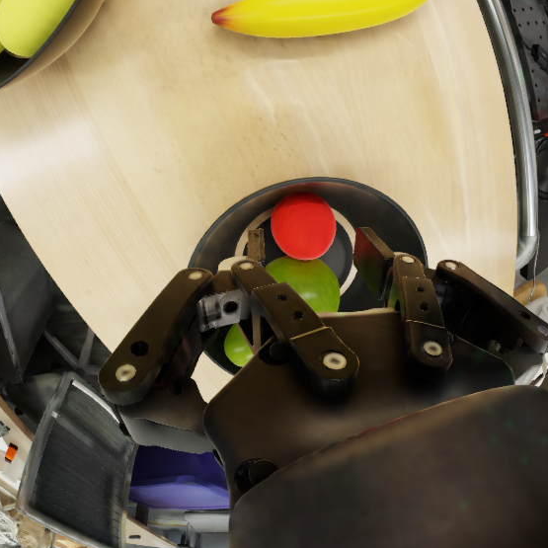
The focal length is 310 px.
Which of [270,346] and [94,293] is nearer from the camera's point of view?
[270,346]

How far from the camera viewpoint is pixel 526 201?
0.892ft

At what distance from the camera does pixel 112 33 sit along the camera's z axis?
0.150 metres

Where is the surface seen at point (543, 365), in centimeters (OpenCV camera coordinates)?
(47.5, 16.4, 38.3)

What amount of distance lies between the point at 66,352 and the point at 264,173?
1494 mm

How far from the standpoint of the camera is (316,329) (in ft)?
0.254

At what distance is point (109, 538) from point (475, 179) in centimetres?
132.1

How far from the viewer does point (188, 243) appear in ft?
0.781

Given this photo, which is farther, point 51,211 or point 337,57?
point 51,211

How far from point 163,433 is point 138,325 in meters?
0.031

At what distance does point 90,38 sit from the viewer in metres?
0.149

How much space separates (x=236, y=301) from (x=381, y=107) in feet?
0.607

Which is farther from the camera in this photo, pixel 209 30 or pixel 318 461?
pixel 209 30

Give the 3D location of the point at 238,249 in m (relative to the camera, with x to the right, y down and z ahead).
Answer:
(-0.028, -0.020, 0.245)

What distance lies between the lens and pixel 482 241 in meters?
0.262

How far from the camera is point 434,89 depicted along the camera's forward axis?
0.190 meters

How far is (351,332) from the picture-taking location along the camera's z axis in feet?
0.276
